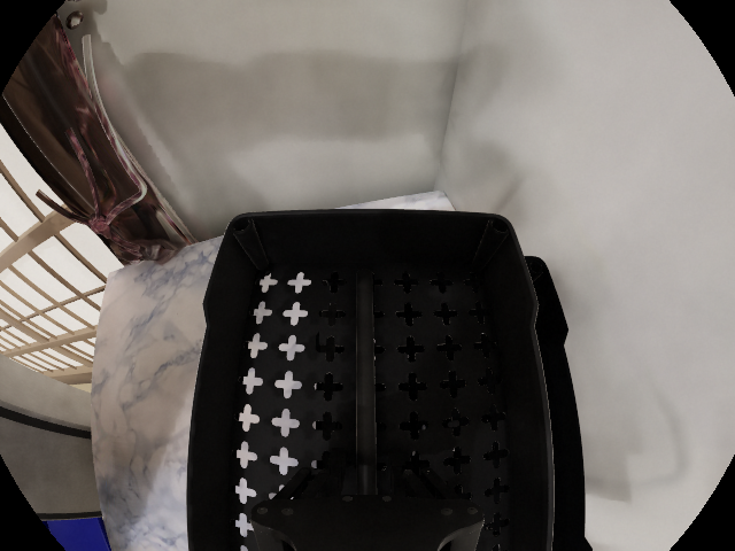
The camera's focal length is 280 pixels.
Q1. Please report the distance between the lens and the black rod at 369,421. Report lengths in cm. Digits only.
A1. 15.4

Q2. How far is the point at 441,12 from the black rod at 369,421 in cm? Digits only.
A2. 42.4

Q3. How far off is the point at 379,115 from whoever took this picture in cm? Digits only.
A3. 34.7

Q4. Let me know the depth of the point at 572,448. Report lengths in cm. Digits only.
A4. 15.5

